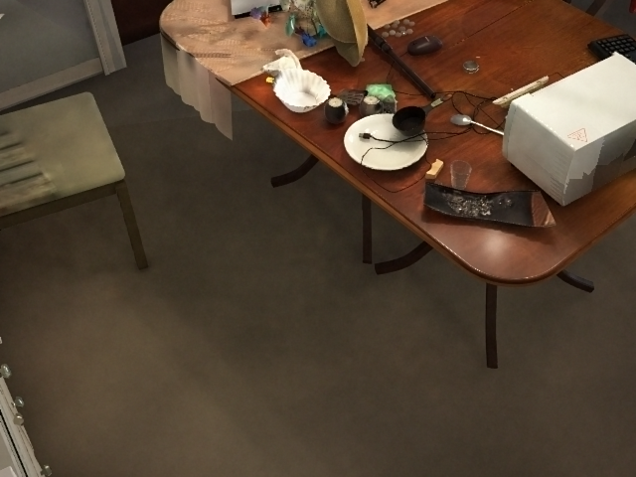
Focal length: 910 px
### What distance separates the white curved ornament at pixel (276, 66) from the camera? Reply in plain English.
The camera is 2.59m from the white curved ornament at pixel (276, 66).

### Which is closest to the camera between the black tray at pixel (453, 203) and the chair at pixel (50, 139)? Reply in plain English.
That would be the black tray.

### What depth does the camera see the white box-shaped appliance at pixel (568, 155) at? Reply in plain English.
2.11m or so.

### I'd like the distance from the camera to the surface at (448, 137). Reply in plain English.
It's roughly 2.41m from the lens.

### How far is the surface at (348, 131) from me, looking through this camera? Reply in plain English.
Roughly 2.43m.

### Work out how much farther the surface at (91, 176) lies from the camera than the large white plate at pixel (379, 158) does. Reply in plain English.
Roughly 0.51m farther from the camera.

